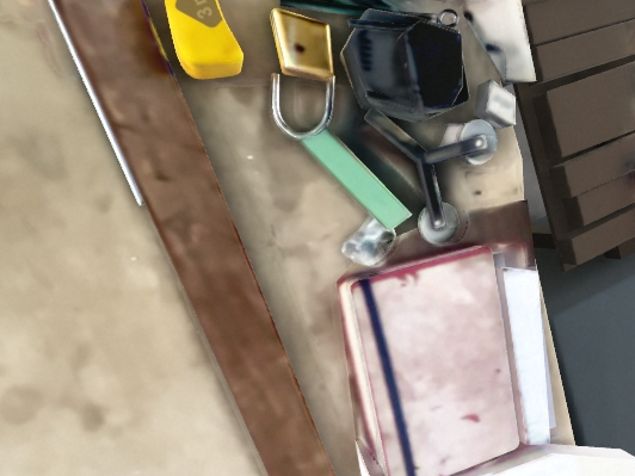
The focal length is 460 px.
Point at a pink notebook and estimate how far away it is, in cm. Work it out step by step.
Location: (441, 351)
Edge pixels: (417, 261), (459, 471)
Size in the image = √((459 − 417)² + (471 − 261)²) = 214 px
Real size ≈ 20.5 cm
Depth = focal length × real size ÷ size in the image = 460 × 20.5 ÷ 214 = 44.1 cm
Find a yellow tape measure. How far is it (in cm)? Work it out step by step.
Location: (199, 29)
Edge pixels: (171, 35), (220, 11)
Size in the image = √((220 − 171)² + (35 − 11)²) = 55 px
Real size ≈ 3.8 cm
Depth = focal length × real size ÷ size in the image = 460 × 3.8 ÷ 55 = 31.8 cm
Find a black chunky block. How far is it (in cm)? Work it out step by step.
Location: (421, 61)
Edge pixels: (340, 53), (466, 80)
Size in the image = √((466 − 340)² + (80 − 53)²) = 129 px
Real size ≈ 10.7 cm
Depth = focal length × real size ÷ size in the image = 460 × 10.7 ÷ 129 = 38.2 cm
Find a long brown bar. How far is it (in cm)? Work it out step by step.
Location: (143, 98)
Edge pixels: (172, 264), (239, 235)
Size in the image = √((239 − 172)² + (264 − 235)²) = 73 px
Real size ≈ 5.3 cm
Depth = focal length × real size ÷ size in the image = 460 × 5.3 ÷ 73 = 33.4 cm
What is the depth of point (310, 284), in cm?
39.6
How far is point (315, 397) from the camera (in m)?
0.41
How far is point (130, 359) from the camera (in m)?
0.35
